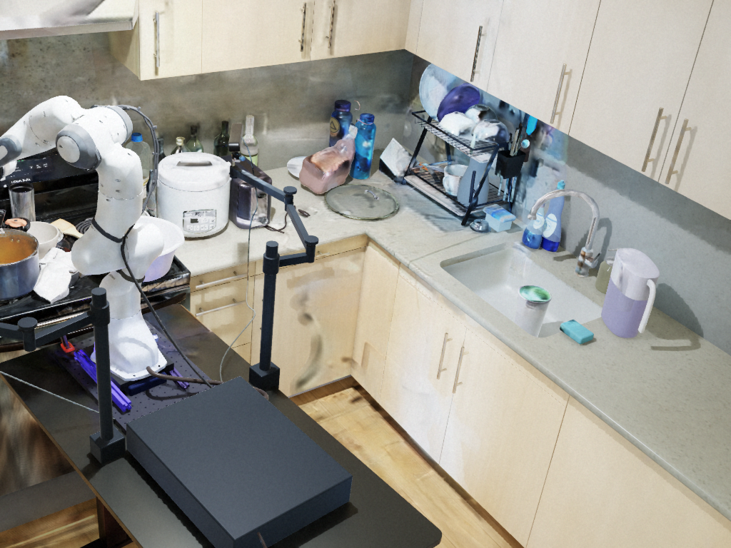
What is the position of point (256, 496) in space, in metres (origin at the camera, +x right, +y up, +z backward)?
(-0.257, -0.527, -2.136)

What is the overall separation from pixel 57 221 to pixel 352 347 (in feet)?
4.39

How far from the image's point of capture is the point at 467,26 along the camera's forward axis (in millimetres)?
3289

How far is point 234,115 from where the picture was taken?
3653 mm

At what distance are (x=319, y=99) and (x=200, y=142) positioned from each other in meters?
0.57

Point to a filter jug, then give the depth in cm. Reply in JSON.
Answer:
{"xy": [626, 272], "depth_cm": 296.1}

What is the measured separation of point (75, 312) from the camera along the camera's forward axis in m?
2.86

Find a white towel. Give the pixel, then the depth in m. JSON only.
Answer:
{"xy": [54, 268], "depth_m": 2.865}

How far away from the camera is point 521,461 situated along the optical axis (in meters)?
3.13

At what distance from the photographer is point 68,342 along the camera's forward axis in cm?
266.2

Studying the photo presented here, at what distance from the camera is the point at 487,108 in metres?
3.66

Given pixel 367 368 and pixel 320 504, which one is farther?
pixel 367 368

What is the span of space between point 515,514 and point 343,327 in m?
1.05

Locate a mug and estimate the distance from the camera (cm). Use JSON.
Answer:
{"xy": [455, 171], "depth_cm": 376.8}

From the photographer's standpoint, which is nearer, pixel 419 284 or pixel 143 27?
pixel 143 27

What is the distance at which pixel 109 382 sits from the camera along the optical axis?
7.229 ft

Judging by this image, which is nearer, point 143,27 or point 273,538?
point 273,538

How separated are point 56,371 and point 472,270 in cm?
163.0

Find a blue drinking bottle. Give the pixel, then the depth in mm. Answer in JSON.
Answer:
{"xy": [368, 127], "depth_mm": 3775}

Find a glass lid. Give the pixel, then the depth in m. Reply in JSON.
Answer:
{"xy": [361, 203], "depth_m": 3.637}

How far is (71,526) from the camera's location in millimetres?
3217

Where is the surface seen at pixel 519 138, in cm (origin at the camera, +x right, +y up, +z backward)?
(58.7, 51.9, -345.4)
